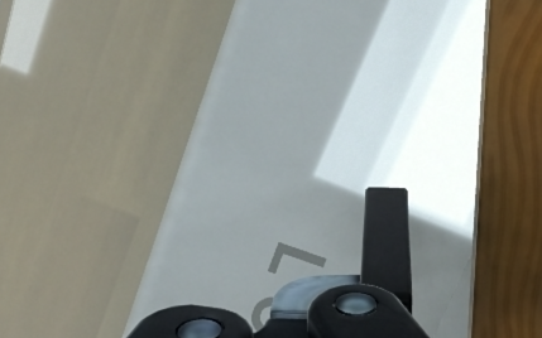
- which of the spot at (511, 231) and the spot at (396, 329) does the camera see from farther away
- The spot at (511, 231)
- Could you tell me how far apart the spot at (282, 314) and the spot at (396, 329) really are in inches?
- Approx. 0.8 in
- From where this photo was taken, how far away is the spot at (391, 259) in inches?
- Approx. 5.4 in
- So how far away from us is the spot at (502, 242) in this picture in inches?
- Approx. 6.1 in
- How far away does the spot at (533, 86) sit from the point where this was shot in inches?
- Approx. 5.7 in
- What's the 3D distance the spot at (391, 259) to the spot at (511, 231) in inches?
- Approx. 1.0 in
